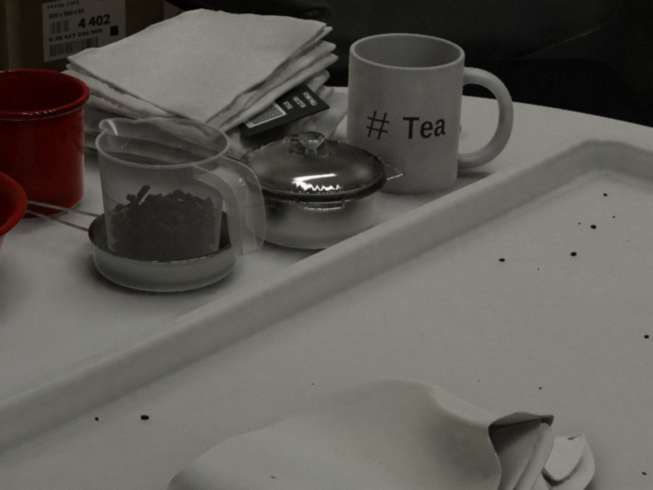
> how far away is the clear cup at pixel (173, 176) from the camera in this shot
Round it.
3 feet
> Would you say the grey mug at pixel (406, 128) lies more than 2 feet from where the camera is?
yep
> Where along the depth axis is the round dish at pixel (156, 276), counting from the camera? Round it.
4 feet
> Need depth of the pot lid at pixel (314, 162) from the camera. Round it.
4 feet
